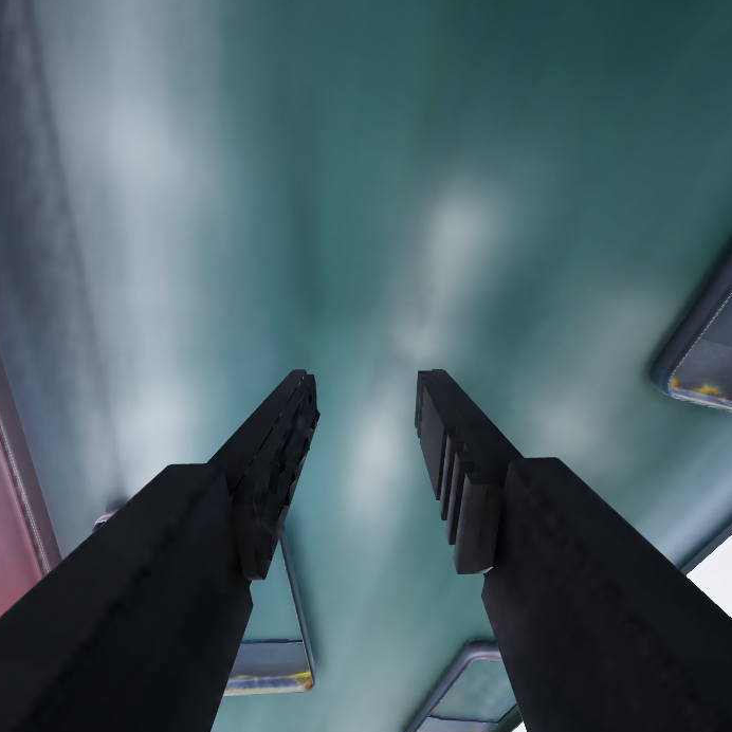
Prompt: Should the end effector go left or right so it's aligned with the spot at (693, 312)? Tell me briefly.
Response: My answer: right.

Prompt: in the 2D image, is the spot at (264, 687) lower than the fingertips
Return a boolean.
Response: True.

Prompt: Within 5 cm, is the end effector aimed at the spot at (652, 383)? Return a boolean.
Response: False

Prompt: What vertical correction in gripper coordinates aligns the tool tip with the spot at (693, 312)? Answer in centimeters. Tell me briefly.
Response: Go 1.9 cm up.

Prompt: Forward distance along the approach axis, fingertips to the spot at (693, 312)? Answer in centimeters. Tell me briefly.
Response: It's 1.9 cm.

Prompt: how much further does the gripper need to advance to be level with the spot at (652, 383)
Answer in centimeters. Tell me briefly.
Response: I'd say 2.1 cm.

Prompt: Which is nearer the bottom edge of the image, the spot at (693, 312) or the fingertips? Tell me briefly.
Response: The fingertips are nearer the bottom of the image than the spot at (693, 312).

